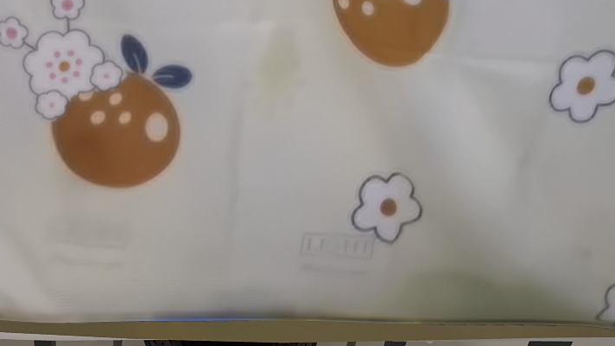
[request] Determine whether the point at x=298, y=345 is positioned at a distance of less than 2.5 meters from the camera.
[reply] Yes
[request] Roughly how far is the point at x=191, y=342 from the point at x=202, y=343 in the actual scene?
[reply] Approximately 0.11 meters.
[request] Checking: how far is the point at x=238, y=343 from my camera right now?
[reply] Somewhere near 1.66 meters.
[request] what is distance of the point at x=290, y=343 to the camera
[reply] About 1.68 meters.
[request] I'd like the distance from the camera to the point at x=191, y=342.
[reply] It's roughly 1.74 meters from the lens.
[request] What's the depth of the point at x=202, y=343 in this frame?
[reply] It's 1.64 meters away.
